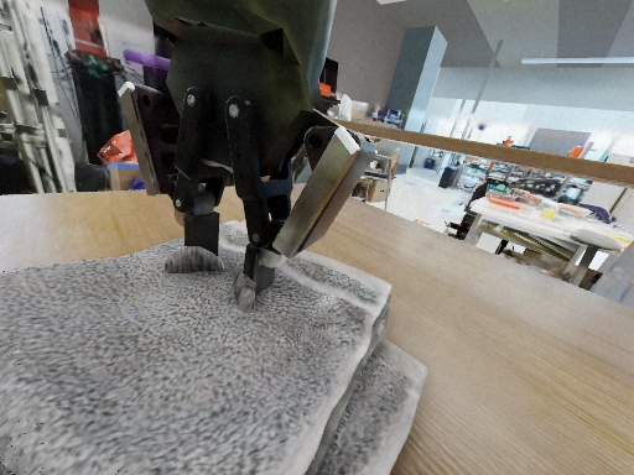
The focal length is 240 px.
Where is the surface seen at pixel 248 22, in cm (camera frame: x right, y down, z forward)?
(-2.3, -7.1, 8.1)

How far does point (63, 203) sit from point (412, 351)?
34.0cm

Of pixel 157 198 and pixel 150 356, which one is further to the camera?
pixel 157 198

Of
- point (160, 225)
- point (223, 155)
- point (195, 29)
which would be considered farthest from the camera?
point (160, 225)

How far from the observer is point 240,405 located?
0.287ft

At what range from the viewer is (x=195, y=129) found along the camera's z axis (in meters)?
0.114

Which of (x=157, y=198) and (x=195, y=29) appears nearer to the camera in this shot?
(x=195, y=29)

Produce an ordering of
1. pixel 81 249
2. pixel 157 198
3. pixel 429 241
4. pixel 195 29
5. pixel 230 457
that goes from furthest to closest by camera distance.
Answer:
pixel 429 241
pixel 157 198
pixel 81 249
pixel 195 29
pixel 230 457

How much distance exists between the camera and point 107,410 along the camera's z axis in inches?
2.97

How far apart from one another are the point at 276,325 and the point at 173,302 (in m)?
0.056

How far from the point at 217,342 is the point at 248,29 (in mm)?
124

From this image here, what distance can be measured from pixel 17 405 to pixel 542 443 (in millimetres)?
200

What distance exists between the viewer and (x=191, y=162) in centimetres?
12.3

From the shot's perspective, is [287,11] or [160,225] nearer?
[287,11]

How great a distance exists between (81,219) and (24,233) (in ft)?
0.123

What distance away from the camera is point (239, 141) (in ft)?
0.346

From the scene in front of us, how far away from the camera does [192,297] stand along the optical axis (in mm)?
136

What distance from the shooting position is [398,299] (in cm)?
19.5

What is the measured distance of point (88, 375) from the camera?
8.4cm

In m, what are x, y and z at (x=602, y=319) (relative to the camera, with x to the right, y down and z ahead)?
(0.262, 0.076, 0.224)

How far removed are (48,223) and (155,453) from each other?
240 millimetres

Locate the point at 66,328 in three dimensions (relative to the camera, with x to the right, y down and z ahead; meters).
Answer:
(-0.101, 0.037, 0.099)

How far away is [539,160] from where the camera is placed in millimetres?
247
